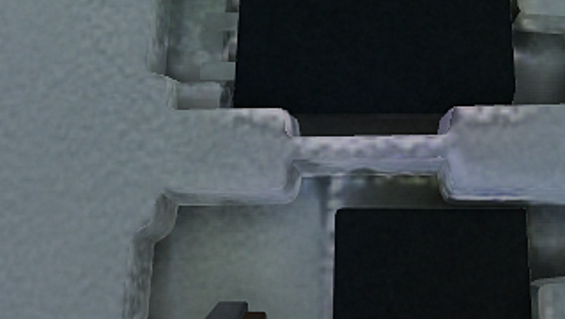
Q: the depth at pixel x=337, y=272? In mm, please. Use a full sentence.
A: The depth of pixel x=337, y=272 is 126 mm.
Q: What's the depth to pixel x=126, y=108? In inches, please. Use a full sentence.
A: Pixel x=126, y=108 sits 5.4 in from the camera.
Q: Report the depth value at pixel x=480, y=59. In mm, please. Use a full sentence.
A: The camera is separated from pixel x=480, y=59 by 131 mm.
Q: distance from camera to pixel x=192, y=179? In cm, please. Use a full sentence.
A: In this image, the depth of pixel x=192, y=179 is roughly 13.1 cm.
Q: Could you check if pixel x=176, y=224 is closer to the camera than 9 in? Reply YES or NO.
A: YES.
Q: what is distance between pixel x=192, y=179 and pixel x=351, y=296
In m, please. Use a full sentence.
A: The real-world distance between pixel x=192, y=179 and pixel x=351, y=296 is approximately 0.038 m.
